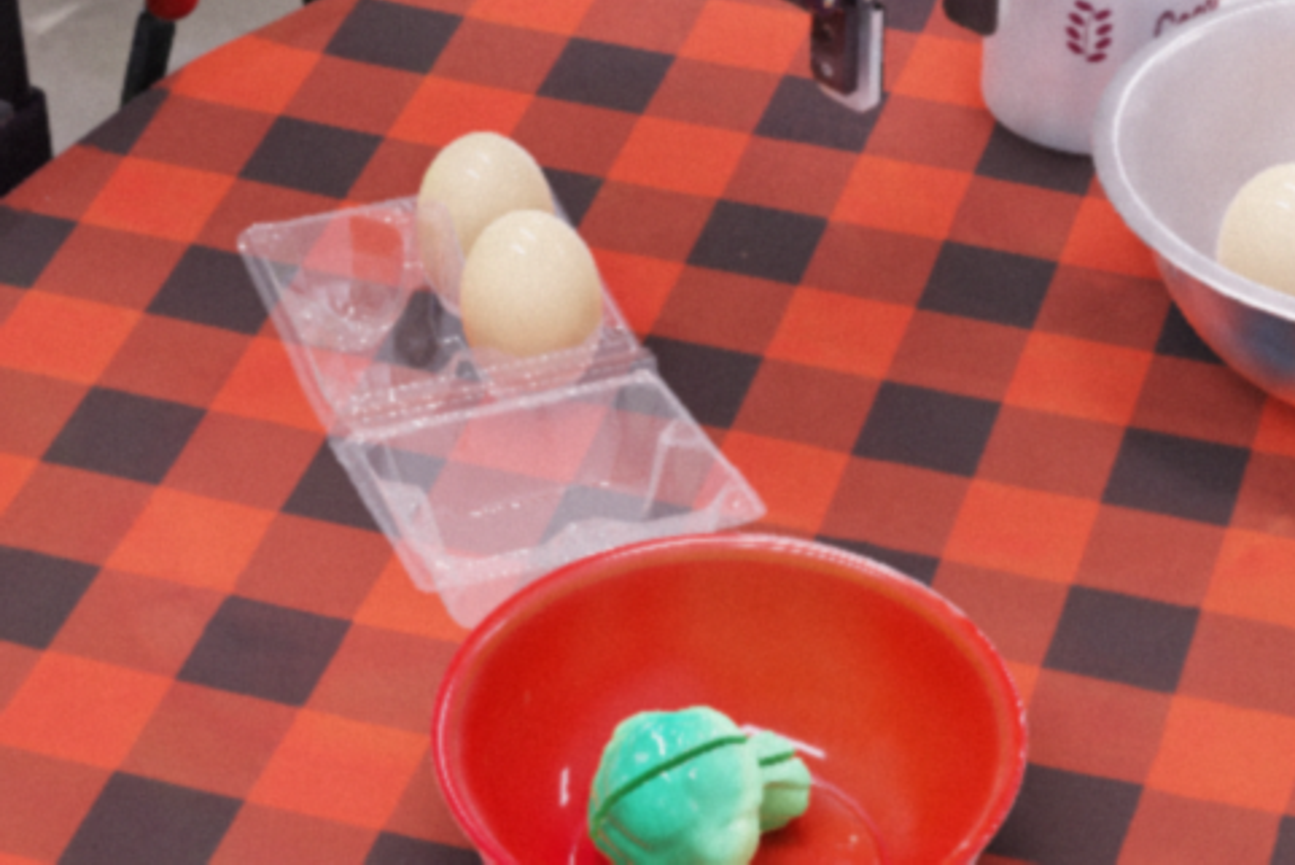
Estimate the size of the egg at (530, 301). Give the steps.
True size ≈ 4.4 cm
Opposite edges: (516, 213), (539, 352)
Apparent size = √((539 - 516)² + (352 - 213)²) = 141 px
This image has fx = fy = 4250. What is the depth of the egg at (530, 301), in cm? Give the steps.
Depth = focal length × true size / apparent size = 4250 × 4.4 / 141 = 132.6 cm
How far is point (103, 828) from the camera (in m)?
1.20
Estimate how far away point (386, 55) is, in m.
1.53
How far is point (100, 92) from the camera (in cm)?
282.2
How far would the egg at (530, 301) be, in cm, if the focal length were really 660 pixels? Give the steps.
Depth = focal length × true size / apparent size = 660 × 4.4 / 141 = 20.6 cm
